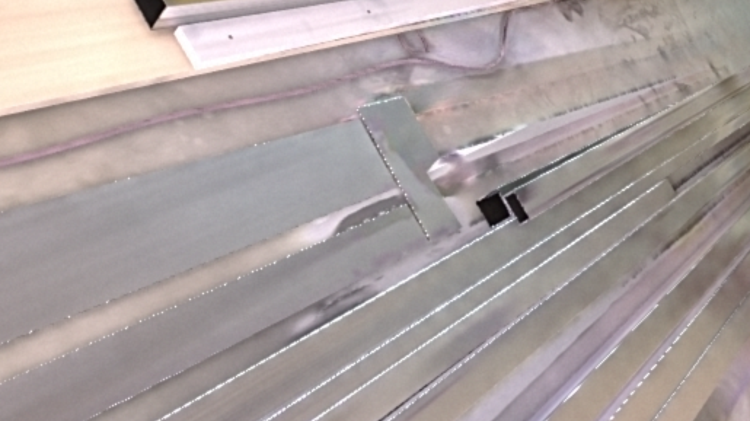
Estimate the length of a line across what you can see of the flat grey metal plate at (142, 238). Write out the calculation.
Real size ≈ 11.7 cm
Edges: (119, 180), (159, 280)
Size in pixels = sqrt((159 - 119)^2 + (280 - 180)^2) = 108 px
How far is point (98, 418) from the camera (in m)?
0.707
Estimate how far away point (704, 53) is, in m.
2.060
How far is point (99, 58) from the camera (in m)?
0.852
